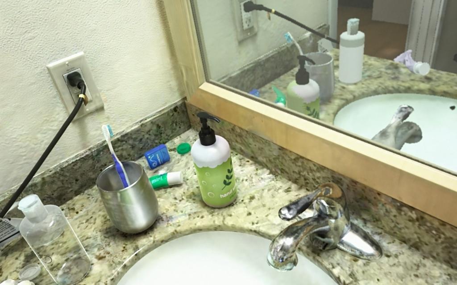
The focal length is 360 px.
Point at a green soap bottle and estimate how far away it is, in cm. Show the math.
Location: (211, 166)
Endpoints: (196, 175), (233, 167)
Size in pixels = √((233 - 196)² + (175 - 167)²) = 38 px
Real size ≈ 6.5 cm
Depth = focal length × real size / size in pixels = 360 × 6.5 / 38 = 61.6 cm
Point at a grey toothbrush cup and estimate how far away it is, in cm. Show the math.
Location: (125, 215)
Endpoints: (104, 207), (152, 187)
Size in pixels = √((152 - 104)² + (207 - 187)²) = 52 px
Real size ≈ 8.3 cm
Depth = focal length × real size / size in pixels = 360 × 8.3 / 52 = 57.5 cm
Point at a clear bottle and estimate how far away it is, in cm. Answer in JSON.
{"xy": [47, 243], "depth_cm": 50.6}
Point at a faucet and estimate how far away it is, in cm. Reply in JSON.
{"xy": [331, 194], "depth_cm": 49.9}
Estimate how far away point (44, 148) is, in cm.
68.2
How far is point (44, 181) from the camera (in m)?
0.68
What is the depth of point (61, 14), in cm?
62.0
